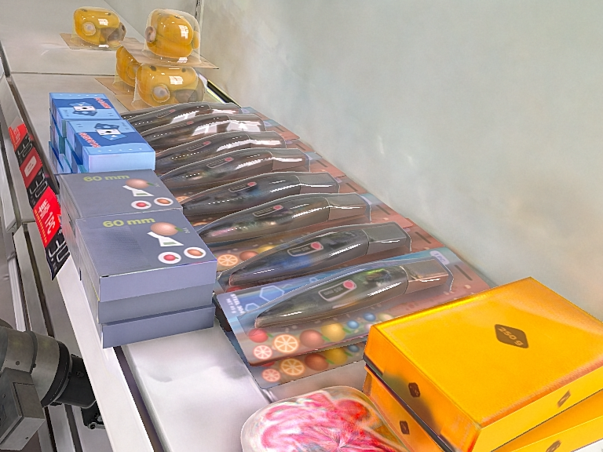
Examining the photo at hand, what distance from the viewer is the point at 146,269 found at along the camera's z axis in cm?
36.1

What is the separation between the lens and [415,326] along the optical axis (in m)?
0.339

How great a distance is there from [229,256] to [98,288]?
0.413 ft

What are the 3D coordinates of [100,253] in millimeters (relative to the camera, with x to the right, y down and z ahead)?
(-135, 19, 368)

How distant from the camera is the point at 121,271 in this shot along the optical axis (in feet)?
1.164

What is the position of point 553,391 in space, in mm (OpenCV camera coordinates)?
(140, 92, 305)

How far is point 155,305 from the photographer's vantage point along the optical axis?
379 mm

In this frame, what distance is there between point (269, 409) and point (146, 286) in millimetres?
116

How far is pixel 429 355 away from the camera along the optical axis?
315 mm

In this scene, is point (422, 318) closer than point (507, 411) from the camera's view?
No

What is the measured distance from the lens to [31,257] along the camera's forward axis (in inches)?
37.93

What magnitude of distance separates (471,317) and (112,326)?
0.237 meters

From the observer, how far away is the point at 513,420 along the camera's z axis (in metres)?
0.290

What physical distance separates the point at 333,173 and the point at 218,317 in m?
0.257

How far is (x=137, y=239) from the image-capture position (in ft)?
1.286

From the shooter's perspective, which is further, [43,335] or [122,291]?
[43,335]

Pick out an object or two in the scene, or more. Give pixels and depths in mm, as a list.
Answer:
- grey box [199,299]: 395 mm
- blue box [120,151]: 488 mm
- yellow toy pack [174,32]: 812 mm
- orange box [498,335]: 344 mm
- tool pack [438,276]: 429 mm

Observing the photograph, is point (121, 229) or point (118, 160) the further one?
point (118, 160)
